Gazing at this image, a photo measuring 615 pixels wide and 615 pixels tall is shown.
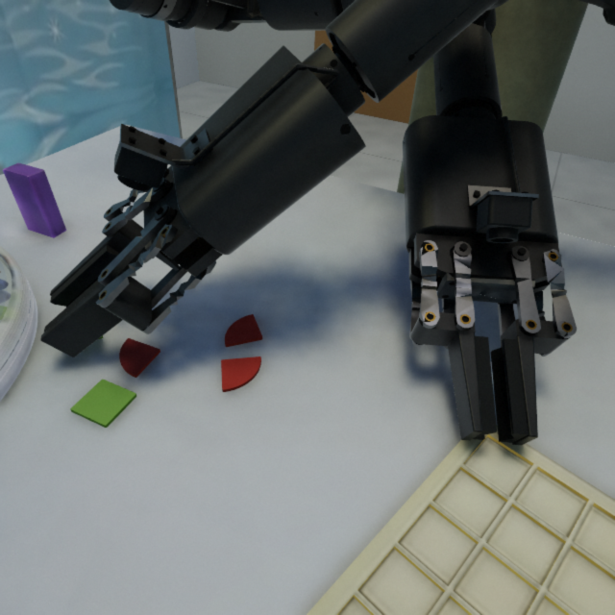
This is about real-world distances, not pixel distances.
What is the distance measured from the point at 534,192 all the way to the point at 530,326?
3.64 inches

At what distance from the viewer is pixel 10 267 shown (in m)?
0.338

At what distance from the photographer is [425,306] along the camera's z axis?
279 mm

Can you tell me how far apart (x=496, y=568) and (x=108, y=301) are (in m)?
0.227

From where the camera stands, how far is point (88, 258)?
312mm

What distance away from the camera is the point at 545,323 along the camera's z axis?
279mm

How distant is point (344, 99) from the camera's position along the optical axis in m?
0.252

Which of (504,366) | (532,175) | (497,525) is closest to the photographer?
(497,525)

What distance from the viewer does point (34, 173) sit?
38.9cm

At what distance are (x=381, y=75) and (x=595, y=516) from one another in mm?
245

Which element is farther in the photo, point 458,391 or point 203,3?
point 203,3

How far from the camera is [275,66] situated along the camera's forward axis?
0.873 feet

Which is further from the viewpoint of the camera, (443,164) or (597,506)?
(443,164)

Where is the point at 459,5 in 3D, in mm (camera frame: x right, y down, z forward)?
(73, -145, 234)

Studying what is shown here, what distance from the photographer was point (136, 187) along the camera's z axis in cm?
26.2

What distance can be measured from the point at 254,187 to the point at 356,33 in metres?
0.090

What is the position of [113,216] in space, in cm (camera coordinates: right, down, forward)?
(-12.7, -6.0, 32.0)
